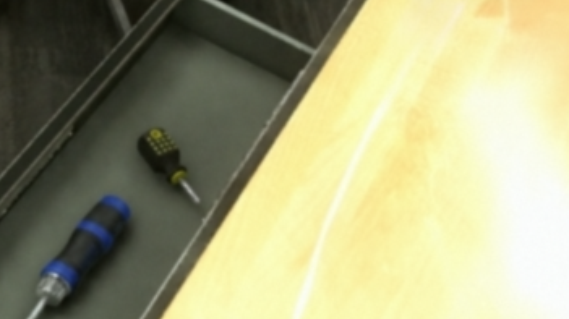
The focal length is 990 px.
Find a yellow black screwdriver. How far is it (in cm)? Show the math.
Pixel: (164, 161)
Edges: (145, 133), (198, 203)
Size in the image = √((198 − 145)² + (203 − 133)²) = 88 px
Actual size ≈ 9.4 cm
Distance from the camera = focal length × actual size ÷ size in the image = 990 × 9.4 ÷ 88 = 105.8 cm
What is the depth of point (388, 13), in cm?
80.9
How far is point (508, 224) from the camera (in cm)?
70.4
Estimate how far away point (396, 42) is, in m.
0.790
